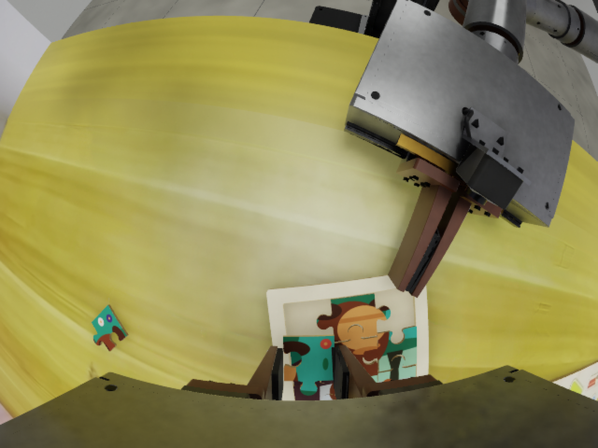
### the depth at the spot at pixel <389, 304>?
Approximately 16.3 cm

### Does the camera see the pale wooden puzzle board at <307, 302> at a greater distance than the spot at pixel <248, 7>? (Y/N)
N

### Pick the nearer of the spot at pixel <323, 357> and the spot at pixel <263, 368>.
The spot at pixel <263, 368>

